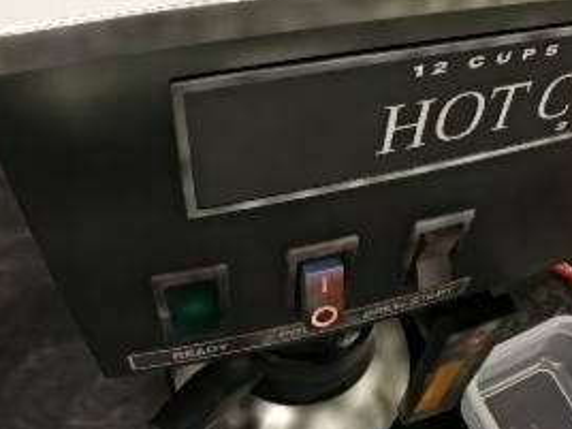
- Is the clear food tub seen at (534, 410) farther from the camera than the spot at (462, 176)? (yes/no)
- Yes.
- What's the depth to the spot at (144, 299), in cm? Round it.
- 12 cm.
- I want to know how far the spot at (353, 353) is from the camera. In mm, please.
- 333 mm.
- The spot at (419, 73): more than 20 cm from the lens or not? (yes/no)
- No.
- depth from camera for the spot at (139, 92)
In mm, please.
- 82 mm.
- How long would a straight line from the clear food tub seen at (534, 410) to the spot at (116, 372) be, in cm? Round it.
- 44 cm.
